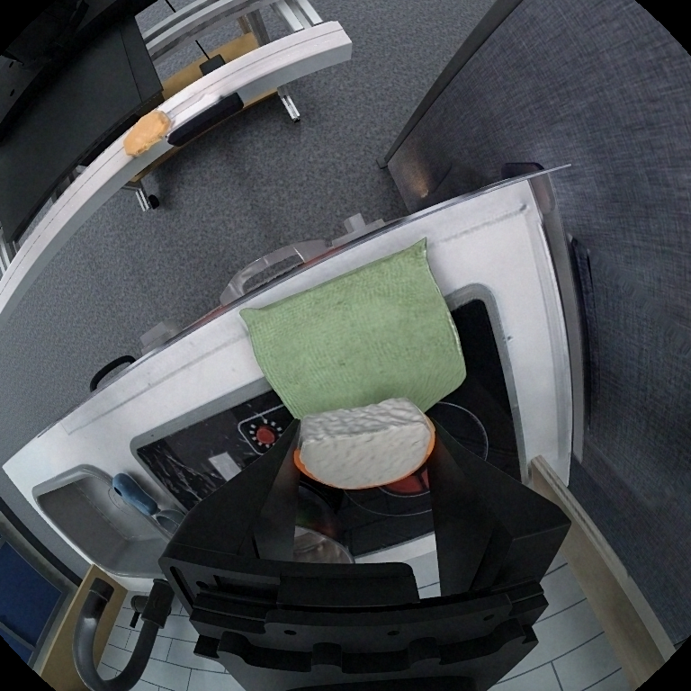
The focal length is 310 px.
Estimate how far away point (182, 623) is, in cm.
24.3
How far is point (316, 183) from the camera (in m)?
0.705
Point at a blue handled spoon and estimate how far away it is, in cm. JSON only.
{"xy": [140, 500], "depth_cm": 19.8}
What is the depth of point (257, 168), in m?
0.684
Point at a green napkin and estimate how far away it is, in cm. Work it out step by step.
Pixel: (349, 360)
Edge pixels: (270, 385), (450, 314)
Size in the image = sqrt((450 - 270)^2 + (385 - 314)^2) = 193 px
Real size: about 10.4 cm
Depth = focal length * real size / size in the image = 310 * 10.4 / 193 = 16.7 cm
